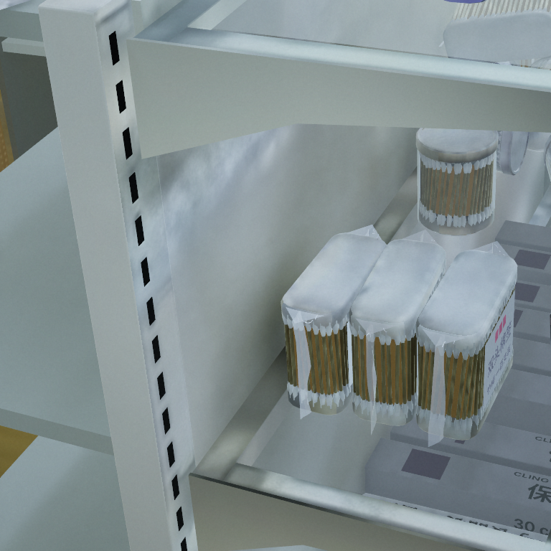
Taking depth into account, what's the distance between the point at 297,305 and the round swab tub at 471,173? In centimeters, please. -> 22.9 cm
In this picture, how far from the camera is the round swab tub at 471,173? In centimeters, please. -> 93.0 cm
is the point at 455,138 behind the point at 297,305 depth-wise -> yes
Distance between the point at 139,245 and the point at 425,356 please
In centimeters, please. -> 18.6 cm
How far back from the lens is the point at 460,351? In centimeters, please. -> 73.3 cm
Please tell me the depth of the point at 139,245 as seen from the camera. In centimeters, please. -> 66.6 cm
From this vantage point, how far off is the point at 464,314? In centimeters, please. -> 74.1 cm
